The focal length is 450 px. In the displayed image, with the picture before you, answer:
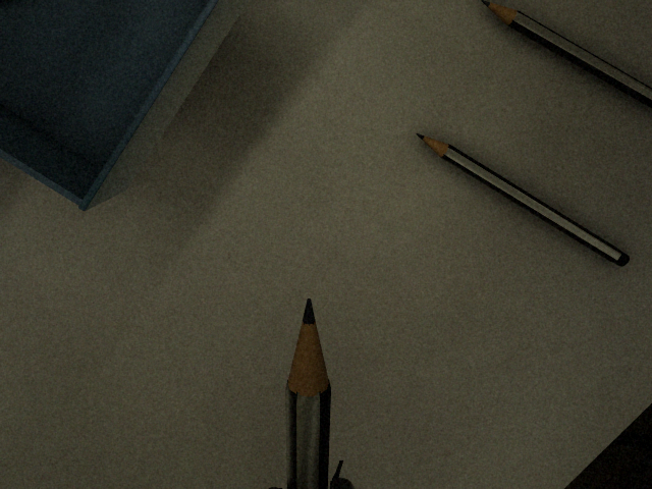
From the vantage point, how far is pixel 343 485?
88 mm

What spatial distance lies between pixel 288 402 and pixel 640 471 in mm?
1977

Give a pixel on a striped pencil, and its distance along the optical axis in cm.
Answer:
(308, 393), 7.5 cm

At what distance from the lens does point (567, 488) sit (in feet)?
5.044

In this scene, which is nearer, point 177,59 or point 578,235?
point 177,59

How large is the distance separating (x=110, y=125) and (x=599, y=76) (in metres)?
0.218

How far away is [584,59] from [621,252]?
10.2 centimetres

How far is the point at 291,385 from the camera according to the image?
76 millimetres

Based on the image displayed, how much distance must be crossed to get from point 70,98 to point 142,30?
3.3 cm

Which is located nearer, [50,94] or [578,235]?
[50,94]

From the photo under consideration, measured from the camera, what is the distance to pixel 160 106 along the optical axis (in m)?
0.131

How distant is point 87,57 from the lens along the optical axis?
14.8cm

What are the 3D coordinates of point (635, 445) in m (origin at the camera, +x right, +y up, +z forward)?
(0.942, -0.613, 1.380)

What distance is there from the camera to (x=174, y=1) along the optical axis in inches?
5.76

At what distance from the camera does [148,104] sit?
121 millimetres

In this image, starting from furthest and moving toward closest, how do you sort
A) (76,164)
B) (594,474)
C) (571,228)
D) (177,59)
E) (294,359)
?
(594,474), (571,228), (76,164), (177,59), (294,359)

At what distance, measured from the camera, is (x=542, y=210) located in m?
0.229

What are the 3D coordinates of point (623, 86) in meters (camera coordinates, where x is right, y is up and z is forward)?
(0.143, 0.076, 0.218)
